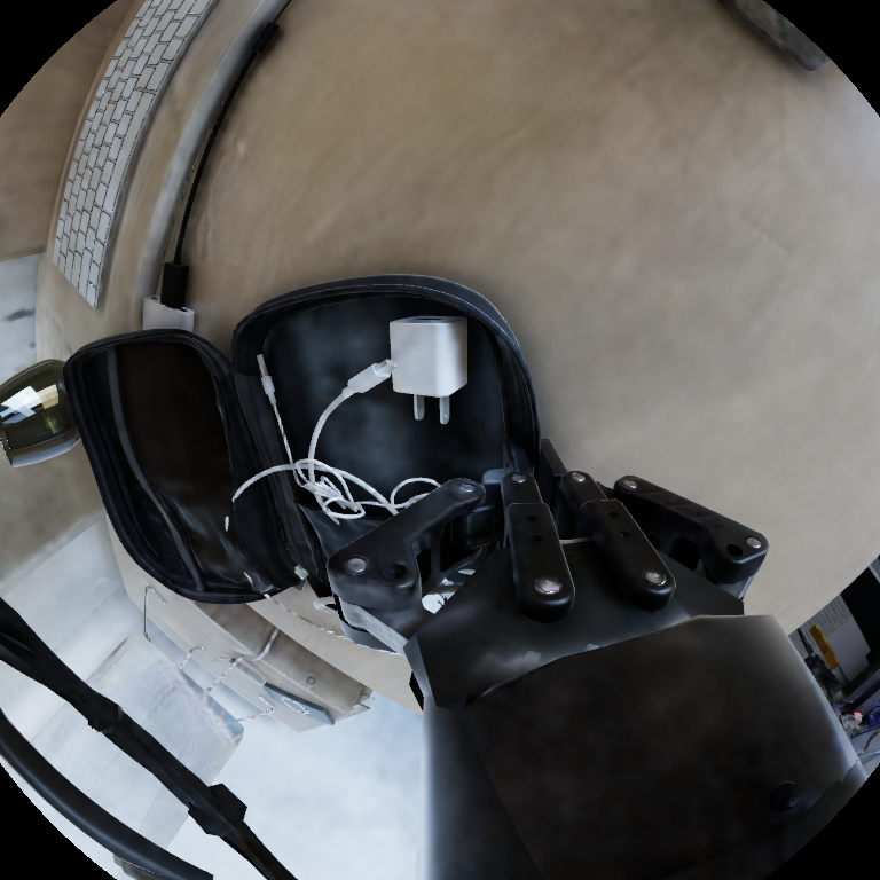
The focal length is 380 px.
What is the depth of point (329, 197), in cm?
15.4
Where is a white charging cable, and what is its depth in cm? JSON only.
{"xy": [384, 370], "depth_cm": 14.9}
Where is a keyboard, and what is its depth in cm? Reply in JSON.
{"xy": [81, 262], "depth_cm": 18.5}
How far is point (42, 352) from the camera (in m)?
0.270
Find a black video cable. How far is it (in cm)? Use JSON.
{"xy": [174, 281], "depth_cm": 18.5}
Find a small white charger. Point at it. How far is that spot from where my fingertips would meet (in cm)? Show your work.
Where the fingertips would meet: at (525, 457), depth ~ 17.1 cm
Small white charger: at (419, 356), depth ~ 14.3 cm
Ahead = object depth - fingertip depth = 14.3 - 17.1 = -2.8 cm
Right of the fingertips ~ -4.7 cm
Down from the fingertips ~ -4.0 cm
Straight-line distance = sqrt(ahead**2 + right**2 + down**2) = sqrt((-2.8)**2 + (-4.7)**2 + (-4.0)**2) = 6.8 cm
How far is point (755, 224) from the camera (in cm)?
10.5
